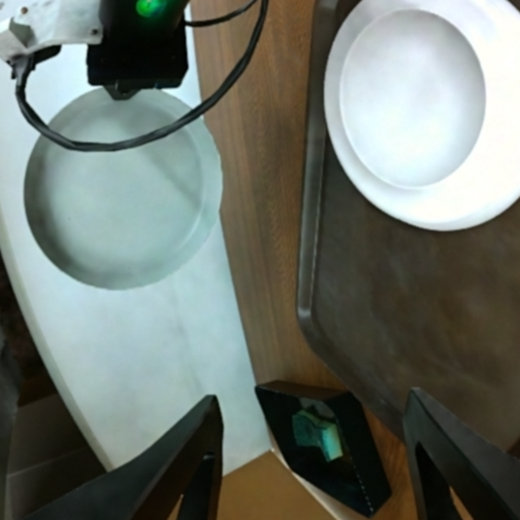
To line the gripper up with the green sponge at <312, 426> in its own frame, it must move 32.2 cm down.
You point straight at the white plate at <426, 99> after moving 7.2 cm right and 9.9 cm up.
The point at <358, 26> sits 24.3 cm from the gripper's fingertips.
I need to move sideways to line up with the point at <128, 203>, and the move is 16.2 cm left.
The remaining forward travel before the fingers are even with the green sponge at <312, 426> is 27.9 cm.
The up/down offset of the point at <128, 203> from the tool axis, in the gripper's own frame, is 2.0 cm up.
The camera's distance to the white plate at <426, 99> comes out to 17.9 cm.
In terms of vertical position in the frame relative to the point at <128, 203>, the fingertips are further down.
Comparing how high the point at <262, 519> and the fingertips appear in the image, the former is lower.
